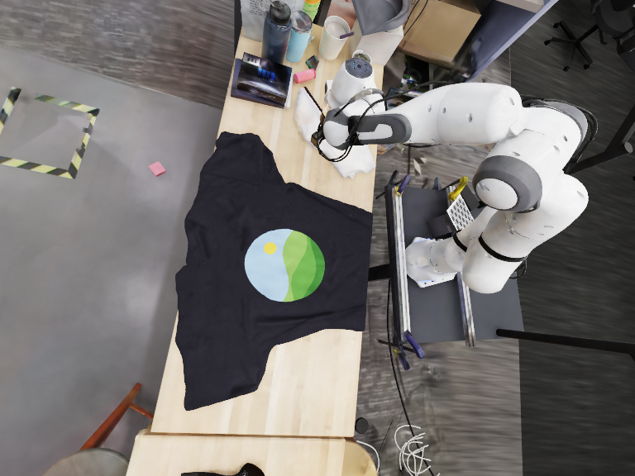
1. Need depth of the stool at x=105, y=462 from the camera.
1.005 m
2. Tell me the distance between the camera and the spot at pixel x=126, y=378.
1.631 m
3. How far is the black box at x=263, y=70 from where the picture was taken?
1.042 m
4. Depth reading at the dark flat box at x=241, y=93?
1.043 m
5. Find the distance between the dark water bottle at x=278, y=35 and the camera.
0.966 m
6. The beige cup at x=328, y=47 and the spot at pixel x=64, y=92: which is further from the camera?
The spot at pixel x=64, y=92
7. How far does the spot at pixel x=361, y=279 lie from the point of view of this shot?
1.044 m
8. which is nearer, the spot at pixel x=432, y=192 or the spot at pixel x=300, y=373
The spot at pixel x=300, y=373
